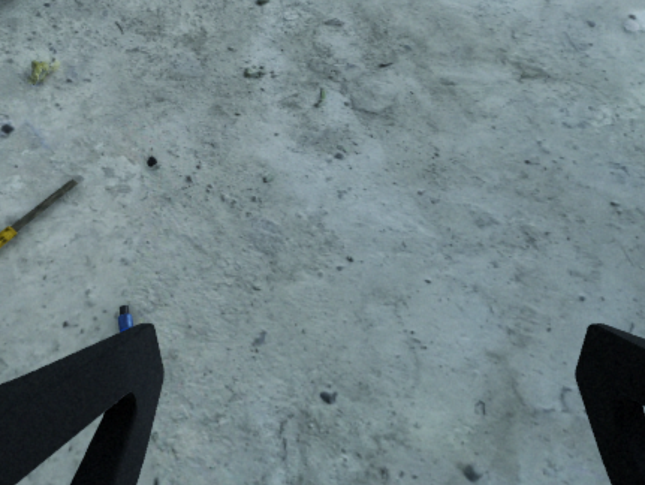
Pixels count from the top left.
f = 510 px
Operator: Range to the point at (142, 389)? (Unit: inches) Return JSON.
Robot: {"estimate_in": 3.9}
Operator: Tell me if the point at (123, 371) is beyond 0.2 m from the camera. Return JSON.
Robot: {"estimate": false}
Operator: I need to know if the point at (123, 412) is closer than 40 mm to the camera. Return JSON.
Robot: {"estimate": false}
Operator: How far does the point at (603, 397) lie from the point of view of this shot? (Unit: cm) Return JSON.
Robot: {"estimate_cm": 9.5}
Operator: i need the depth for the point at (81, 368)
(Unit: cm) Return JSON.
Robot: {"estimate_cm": 7.7}
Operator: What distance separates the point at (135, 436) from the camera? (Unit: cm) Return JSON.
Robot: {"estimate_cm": 9.5}
